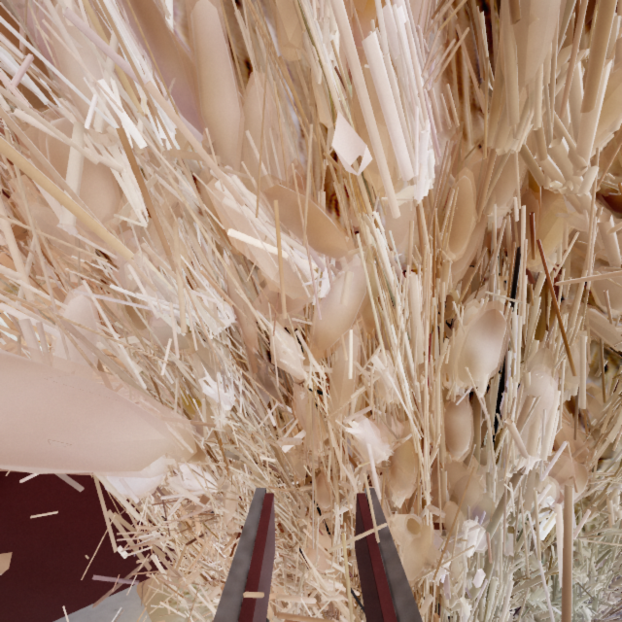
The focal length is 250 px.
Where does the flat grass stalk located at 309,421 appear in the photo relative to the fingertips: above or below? above
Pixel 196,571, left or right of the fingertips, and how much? 0.08 metres left
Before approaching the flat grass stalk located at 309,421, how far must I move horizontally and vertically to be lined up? 0.00 metres left, 0.02 metres up
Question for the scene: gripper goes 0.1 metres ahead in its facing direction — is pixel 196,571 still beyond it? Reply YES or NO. NO
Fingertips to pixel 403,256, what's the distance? 0.10 metres
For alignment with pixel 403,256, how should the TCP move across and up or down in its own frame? 0.04 metres right, 0.09 metres up
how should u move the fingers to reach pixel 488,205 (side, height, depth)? 0.07 metres right, 0.11 metres up, 0.03 metres forward
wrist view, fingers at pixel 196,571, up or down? down
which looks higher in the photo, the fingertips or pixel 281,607 the fingertips
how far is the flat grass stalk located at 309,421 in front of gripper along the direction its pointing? 0.03 metres
